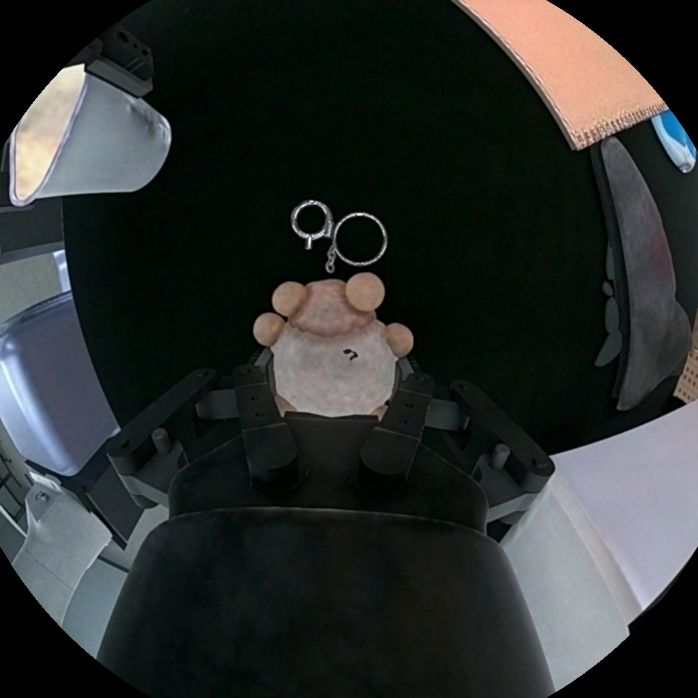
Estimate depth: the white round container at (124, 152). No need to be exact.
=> 3in
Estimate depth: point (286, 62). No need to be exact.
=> 4in
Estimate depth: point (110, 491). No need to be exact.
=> 12in
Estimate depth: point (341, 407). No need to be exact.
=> 5in
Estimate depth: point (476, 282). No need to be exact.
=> 6in
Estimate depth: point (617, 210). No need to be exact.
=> 4in
